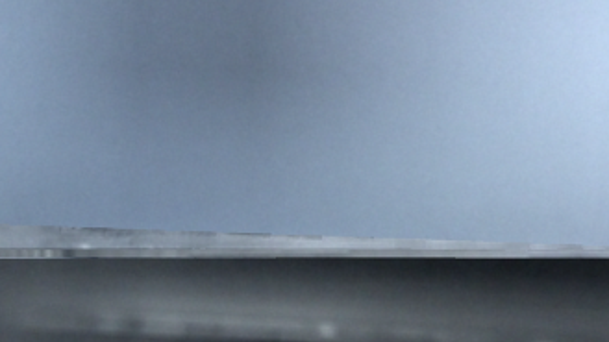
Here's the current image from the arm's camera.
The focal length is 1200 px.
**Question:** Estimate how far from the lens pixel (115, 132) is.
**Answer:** 17.9 cm.

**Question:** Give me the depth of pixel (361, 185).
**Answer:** 17.6 cm.

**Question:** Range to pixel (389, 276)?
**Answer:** 33.7 cm.

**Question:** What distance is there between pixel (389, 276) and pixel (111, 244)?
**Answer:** 16.4 cm.

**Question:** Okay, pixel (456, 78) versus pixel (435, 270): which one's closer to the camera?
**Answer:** Pixel (456, 78).

